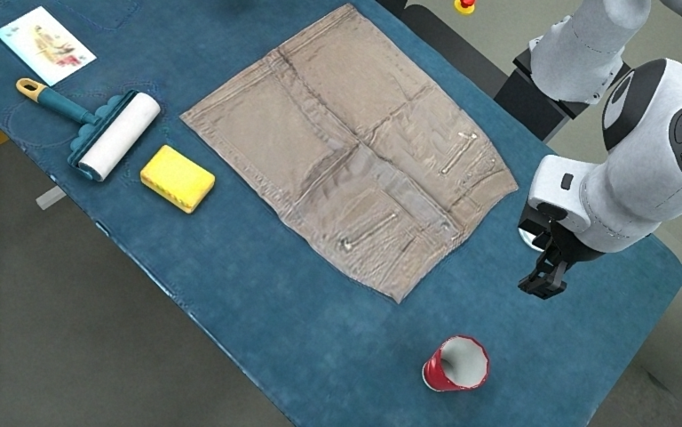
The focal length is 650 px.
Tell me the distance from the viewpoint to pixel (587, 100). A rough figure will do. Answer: 131 cm.
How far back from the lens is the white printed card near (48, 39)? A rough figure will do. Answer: 114 cm.
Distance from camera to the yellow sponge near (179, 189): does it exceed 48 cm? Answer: Yes.
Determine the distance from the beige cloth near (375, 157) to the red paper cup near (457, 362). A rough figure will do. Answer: 38 cm.
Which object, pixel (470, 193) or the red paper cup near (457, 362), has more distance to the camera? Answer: Pixel (470, 193).
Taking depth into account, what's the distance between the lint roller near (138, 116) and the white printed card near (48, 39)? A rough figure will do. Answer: 24 cm.
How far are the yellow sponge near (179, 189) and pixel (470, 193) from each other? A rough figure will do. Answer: 51 cm.
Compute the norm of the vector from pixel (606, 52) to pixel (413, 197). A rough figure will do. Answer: 45 cm.
